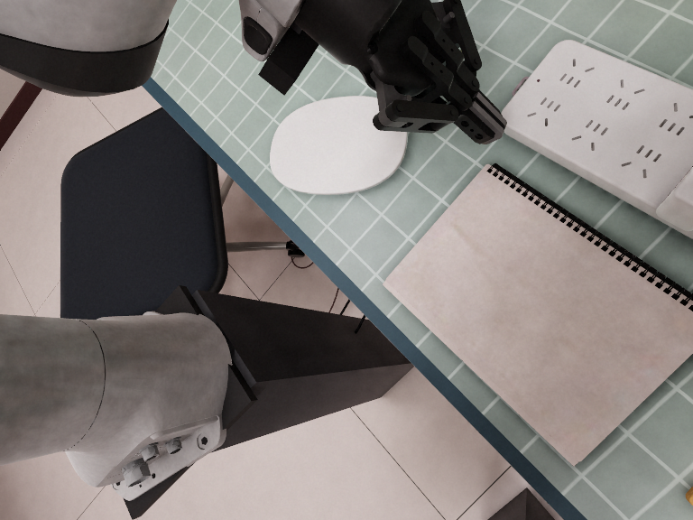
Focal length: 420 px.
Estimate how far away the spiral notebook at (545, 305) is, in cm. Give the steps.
True size ≈ 15.2 cm
Edge pixels: (478, 376), (609, 238)
Size in the image = √((609 - 478)² + (376 - 238)²) = 190 px
Depth = focal length · true size / size in the image = 420 · 15.2 / 190 = 33.6 cm
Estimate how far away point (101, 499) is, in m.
1.435
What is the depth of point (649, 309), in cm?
31.4
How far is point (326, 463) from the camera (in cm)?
114.4
